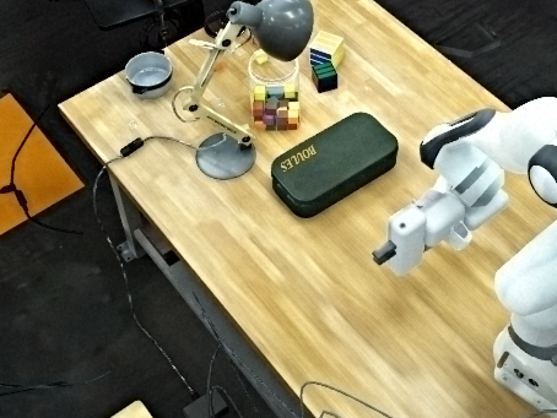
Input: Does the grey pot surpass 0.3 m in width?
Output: no
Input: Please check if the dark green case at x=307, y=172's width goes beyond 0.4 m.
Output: no
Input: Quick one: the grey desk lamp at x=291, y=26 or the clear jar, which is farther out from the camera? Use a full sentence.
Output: In this photo, of the clear jar and the grey desk lamp at x=291, y=26, the more distant one is the clear jar.
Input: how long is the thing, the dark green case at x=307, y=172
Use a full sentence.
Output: The longest measurement of the dark green case at x=307, y=172 is around 0.32 m.
